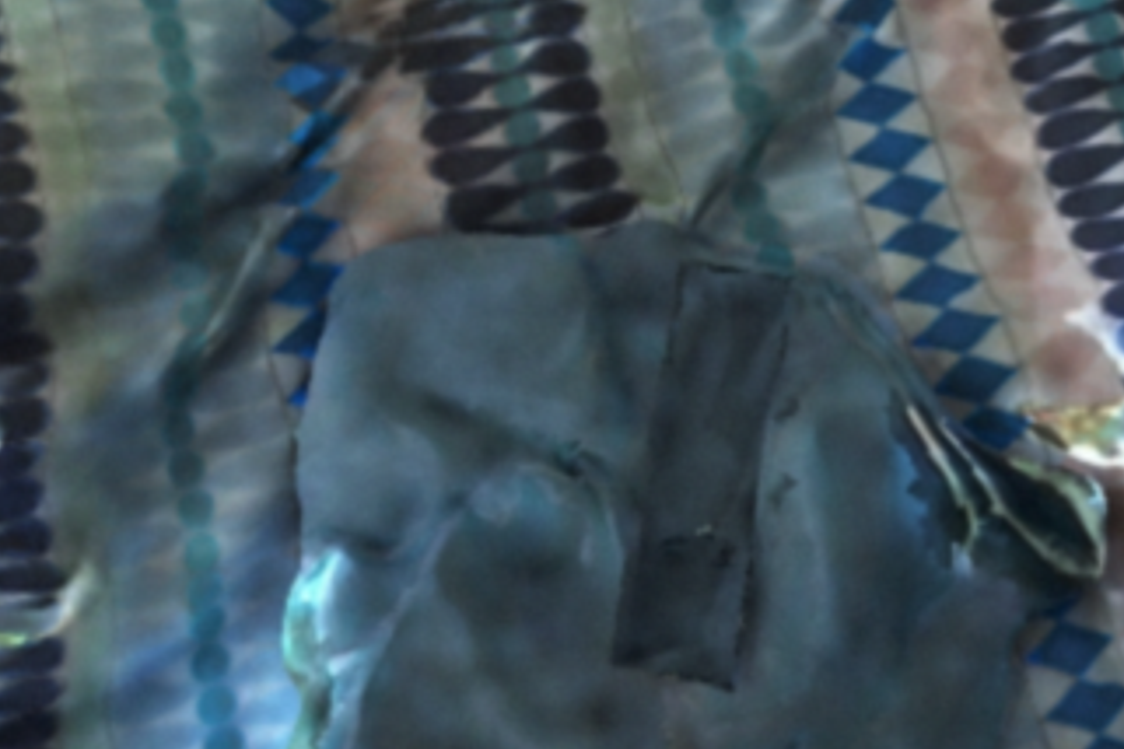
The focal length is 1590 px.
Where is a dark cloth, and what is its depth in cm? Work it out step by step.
Location: (674, 491)
Edges: (301, 547), (1102, 526)
Apparent span = sqrt((1102 - 301)^2 + (547 - 526)^2) = 801 px
Real span: about 34.1 cm
Depth = focal length * real span / apparent span = 1590 * 34.1 / 801 = 67.7 cm
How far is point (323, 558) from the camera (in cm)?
68.0
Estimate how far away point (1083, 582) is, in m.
0.665
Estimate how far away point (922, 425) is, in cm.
68.9
